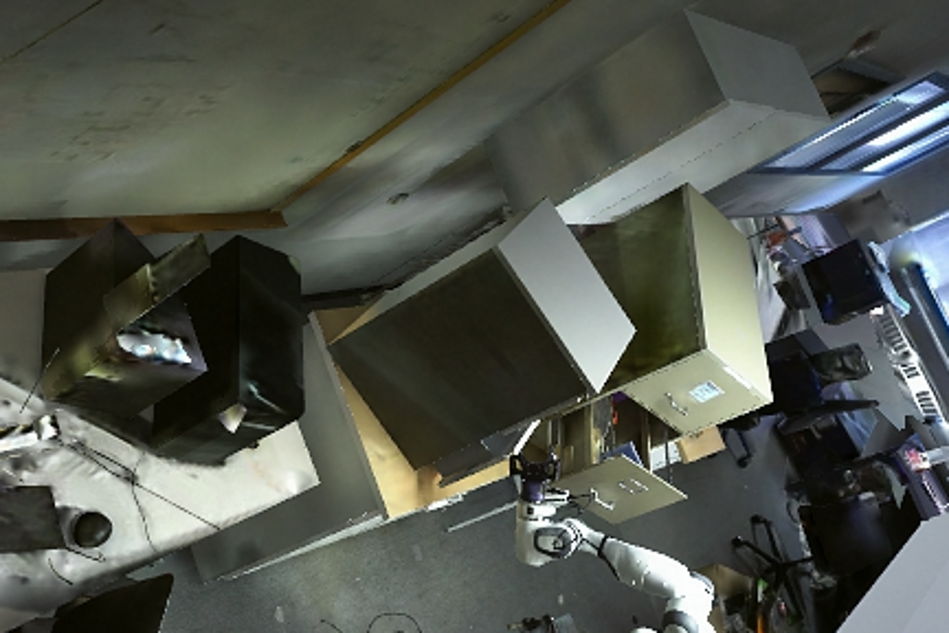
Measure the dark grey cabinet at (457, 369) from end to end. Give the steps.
Physical size ~ 76.5 cm
Edges: (380, 421), (599, 275)
Apparent size = sqrt((599 - 380)**2 + (421 - 275)**2) = 263 px
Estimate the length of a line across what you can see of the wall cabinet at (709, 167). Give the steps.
Physical size ~ 76.5 cm
Edges: (610, 221), (809, 114)
Apparent size = sqrt((809 - 610)**2 + (221 - 114)**2) = 226 px
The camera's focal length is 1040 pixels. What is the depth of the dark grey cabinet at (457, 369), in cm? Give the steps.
Distance from the camera = focal length * physical size / apparent size = 1040 * 76.5 / 263 = 302.5 cm
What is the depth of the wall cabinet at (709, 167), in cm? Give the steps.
Distance from the camera = focal length * physical size / apparent size = 1040 * 76.5 / 226 = 352.0 cm
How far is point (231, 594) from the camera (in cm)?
350.6
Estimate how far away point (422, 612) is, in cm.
414.2
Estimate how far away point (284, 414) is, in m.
2.538
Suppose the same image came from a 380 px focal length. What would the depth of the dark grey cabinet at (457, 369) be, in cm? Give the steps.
Distance from the camera = focal length * physical size / apparent size = 380 * 76.5 / 263 = 110.5 cm
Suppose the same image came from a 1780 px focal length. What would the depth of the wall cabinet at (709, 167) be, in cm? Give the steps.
Distance from the camera = focal length * physical size / apparent size = 1780 * 76.5 / 226 = 602.5 cm
